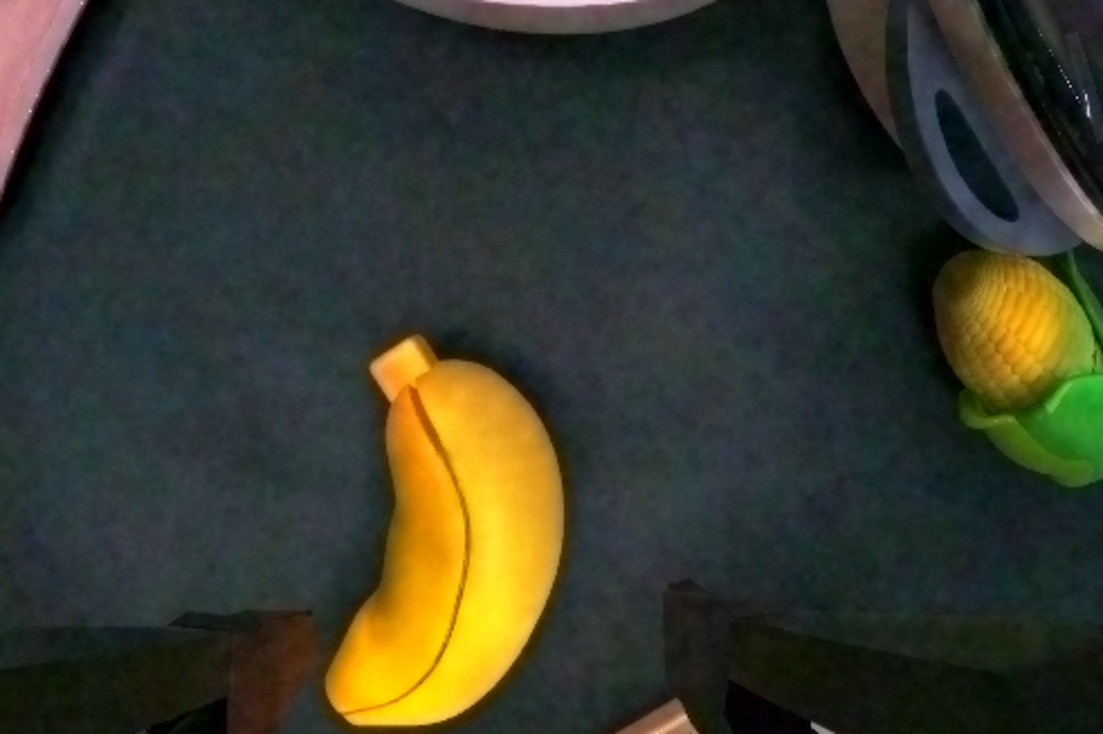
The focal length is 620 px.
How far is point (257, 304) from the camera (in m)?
0.129
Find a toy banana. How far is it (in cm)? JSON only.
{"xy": [466, 441], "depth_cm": 10.6}
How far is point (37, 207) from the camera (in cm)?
11.9
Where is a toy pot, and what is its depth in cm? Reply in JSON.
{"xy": [1012, 171], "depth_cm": 7.4}
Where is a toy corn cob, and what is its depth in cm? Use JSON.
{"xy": [1072, 434], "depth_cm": 9.9}
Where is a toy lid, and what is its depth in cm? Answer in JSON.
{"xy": [1086, 70], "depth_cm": 5.2}
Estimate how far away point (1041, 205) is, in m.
0.076
